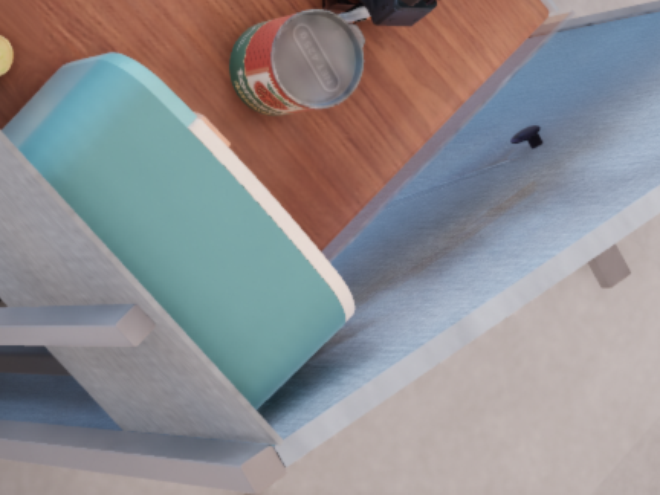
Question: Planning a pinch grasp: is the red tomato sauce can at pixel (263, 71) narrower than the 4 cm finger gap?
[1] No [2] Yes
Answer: [1] No

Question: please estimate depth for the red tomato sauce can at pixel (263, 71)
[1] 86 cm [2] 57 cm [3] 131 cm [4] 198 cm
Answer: [4] 198 cm

